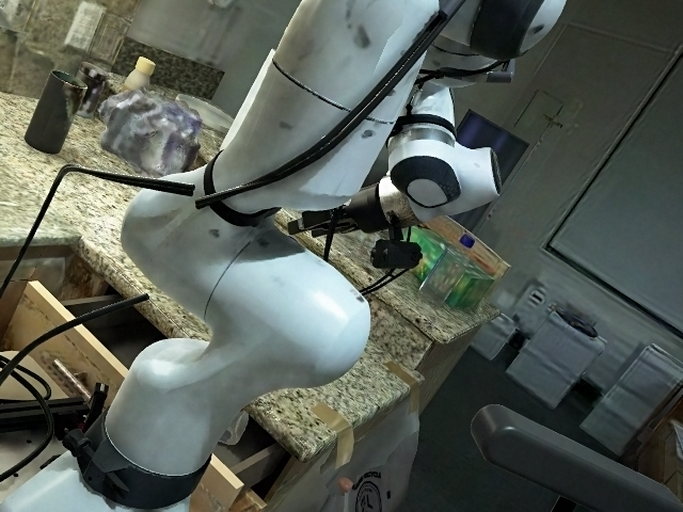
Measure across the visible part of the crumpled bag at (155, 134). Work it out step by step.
Real size ≈ 23.5 cm
Edges: (105, 122), (200, 145)
Size in the image = √((200 - 105)² + (145 - 122)²) = 98 px
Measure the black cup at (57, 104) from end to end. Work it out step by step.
Real size ≈ 17.5 cm
Edges: (39, 151), (70, 75)
Size in the image = √((70 - 39)² + (151 - 75)²) = 82 px
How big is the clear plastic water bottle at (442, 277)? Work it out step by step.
Real size ≈ 15.3 cm
Edges: (426, 302), (464, 245)
Size in the image = √((464 - 426)² + (302 - 245)²) = 69 px
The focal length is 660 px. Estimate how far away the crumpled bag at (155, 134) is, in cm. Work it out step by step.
Distance = focal length × real size / size in the image = 660 × 23.5 / 98 = 158.3 cm
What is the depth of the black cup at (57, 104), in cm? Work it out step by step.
Distance = focal length × real size / size in the image = 660 × 17.5 / 82 = 140.9 cm
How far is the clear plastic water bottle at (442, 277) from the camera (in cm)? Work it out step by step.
Distance = focal length × real size / size in the image = 660 × 15.3 / 69 = 146.3 cm
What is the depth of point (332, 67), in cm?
46.6
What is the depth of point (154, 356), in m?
0.61
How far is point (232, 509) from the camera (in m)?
1.07
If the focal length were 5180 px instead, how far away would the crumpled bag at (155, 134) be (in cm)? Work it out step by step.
Distance = focal length × real size / size in the image = 5180 × 23.5 / 98 = 1242.1 cm
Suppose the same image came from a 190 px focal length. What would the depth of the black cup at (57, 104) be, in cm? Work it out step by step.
Distance = focal length × real size / size in the image = 190 × 17.5 / 82 = 40.5 cm
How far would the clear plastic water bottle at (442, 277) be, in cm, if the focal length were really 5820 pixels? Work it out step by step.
Distance = focal length × real size / size in the image = 5820 × 15.3 / 69 = 1290.5 cm
